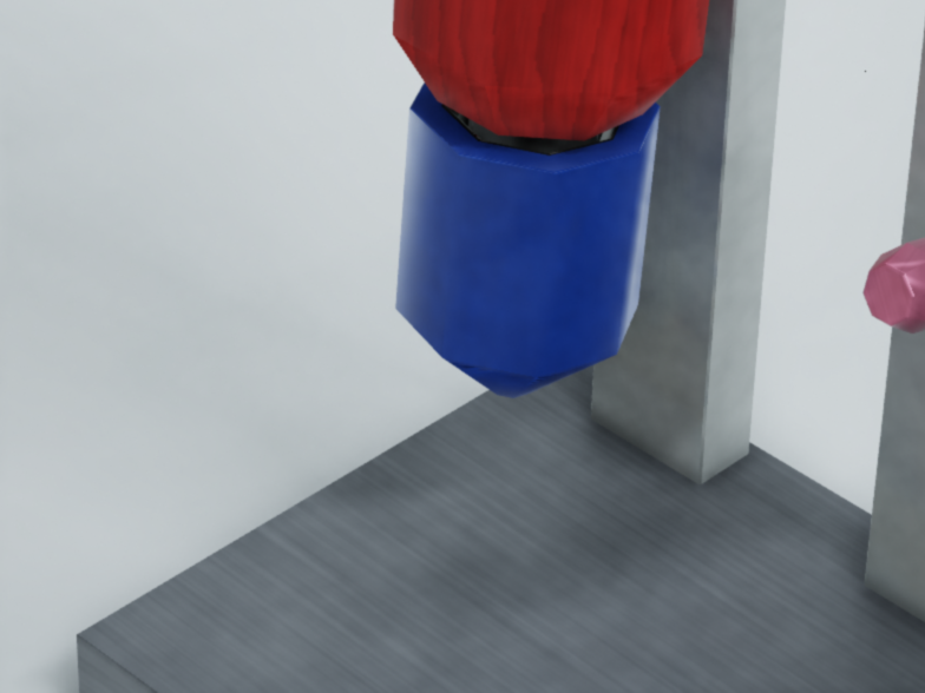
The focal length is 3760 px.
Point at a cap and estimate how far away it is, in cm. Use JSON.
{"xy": [553, 237], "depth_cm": 44.1}
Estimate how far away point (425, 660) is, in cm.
46.4
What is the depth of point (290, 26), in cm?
60.9
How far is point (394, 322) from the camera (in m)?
0.54
